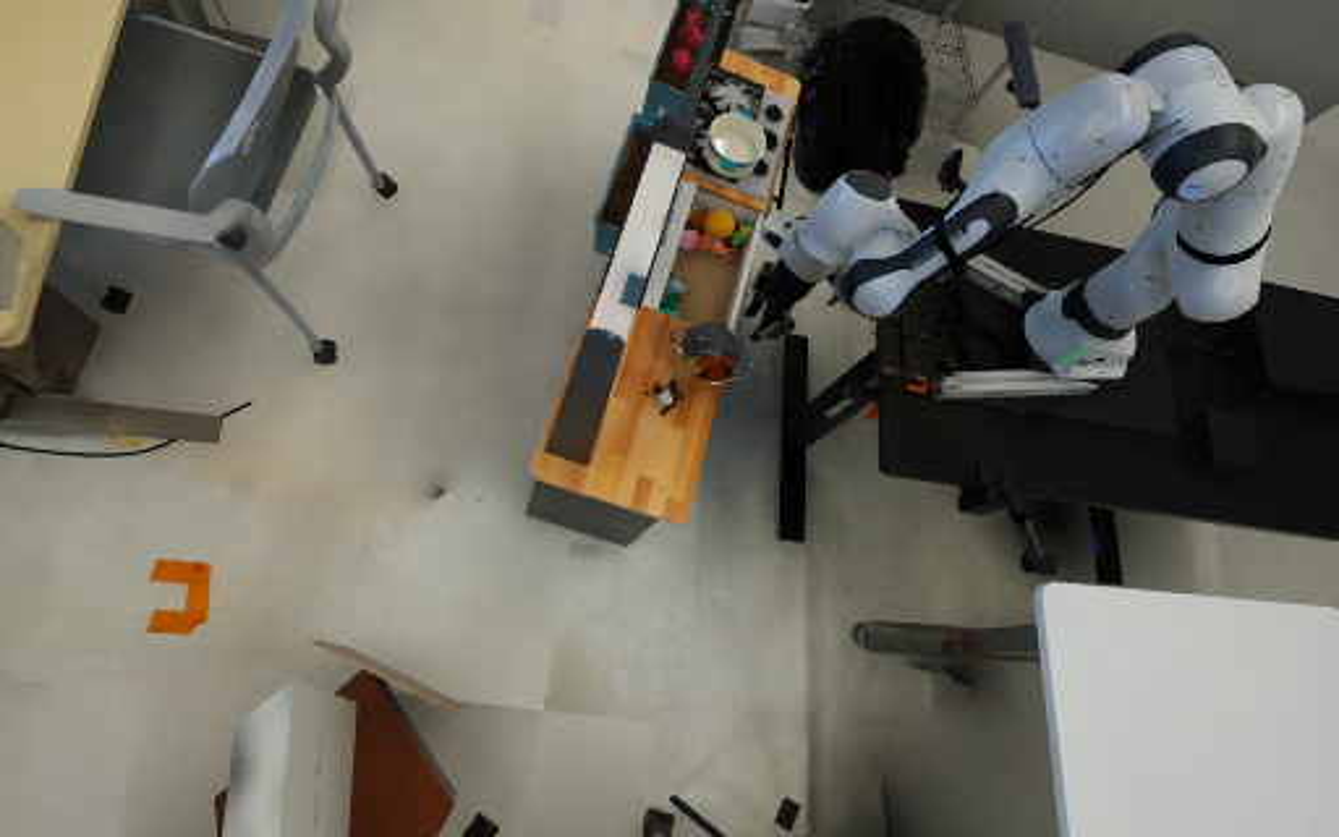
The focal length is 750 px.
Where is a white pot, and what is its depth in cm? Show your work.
Location: (728, 134)
Edges: (719, 115), (747, 172)
Size in pixels = √((747 − 719)² + (172 − 115)²) = 64 px
Real size ≈ 13.4 cm
Distance = focal length × real size / size in pixels = 750 × 13.4 / 64 = 157.0 cm
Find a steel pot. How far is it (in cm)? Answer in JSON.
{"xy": [712, 341], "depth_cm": 150.3}
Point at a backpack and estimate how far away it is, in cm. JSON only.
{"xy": [851, 111], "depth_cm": 235.8}
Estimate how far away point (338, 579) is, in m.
1.74
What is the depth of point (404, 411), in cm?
189.3
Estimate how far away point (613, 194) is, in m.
1.39
